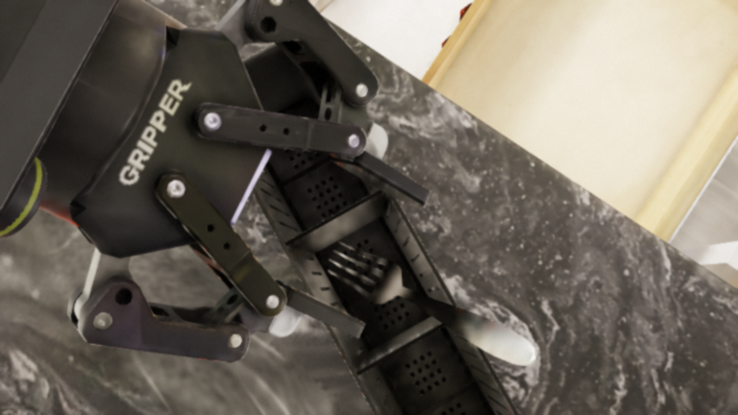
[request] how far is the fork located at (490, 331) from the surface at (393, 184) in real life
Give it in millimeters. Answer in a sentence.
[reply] The surface at (393, 184) and the fork located at (490, 331) are 87 millimeters apart.
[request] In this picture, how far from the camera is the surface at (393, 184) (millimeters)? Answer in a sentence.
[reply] The photo places the surface at (393, 184) at a depth of 307 millimeters.
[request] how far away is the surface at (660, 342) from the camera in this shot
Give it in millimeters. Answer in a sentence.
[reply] From the lens, the surface at (660, 342) is about 483 millimeters away.
